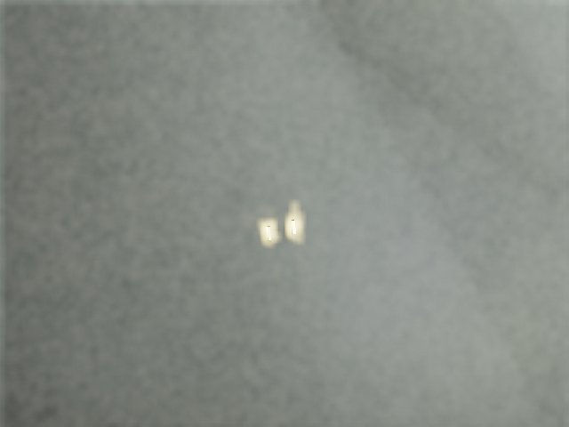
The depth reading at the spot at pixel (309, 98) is 52.4 centimetres.
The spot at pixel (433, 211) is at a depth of 57.5 centimetres.
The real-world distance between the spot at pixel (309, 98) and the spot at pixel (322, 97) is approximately 0.6 centimetres.
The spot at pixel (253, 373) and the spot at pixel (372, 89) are 13.7 centimetres apart.
